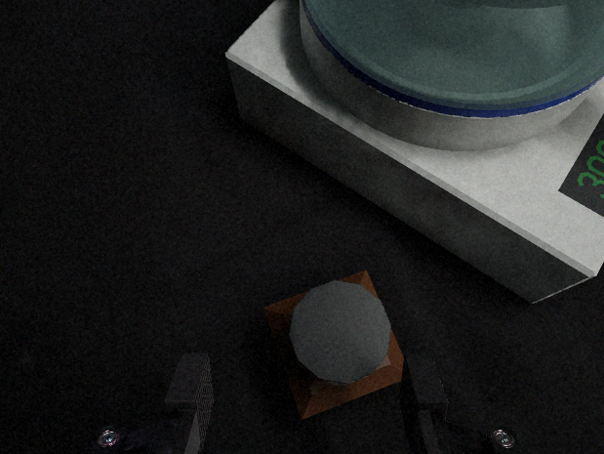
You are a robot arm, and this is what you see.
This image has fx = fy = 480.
range to the grey disc at (344,328)	163 mm.
the spot at pixel (542,236) distance from lens	186 mm.
the spot at pixel (265,345) z-depth	228 mm.
proximity winner the spot at pixel (219,338) vs the spot at pixel (562,185)	The spot at pixel (562,185).
range to the spot at pixel (545,236)	186 mm.
